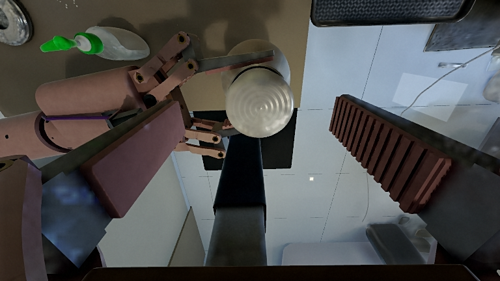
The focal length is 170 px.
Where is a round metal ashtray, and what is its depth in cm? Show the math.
Location: (21, 36)
Edge pixels: (14, 2), (14, 45)
Size in the image = 45 - 2 = 43 px
Actual size: about 8.5 cm
Depth = focal length * actual size / size in the image = 170 * 8.5 / 43 = 33.6 cm
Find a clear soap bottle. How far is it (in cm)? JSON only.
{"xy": [124, 46], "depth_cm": 29.8}
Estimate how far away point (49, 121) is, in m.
0.155
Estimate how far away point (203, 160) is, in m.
1.078
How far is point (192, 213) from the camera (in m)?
1.763
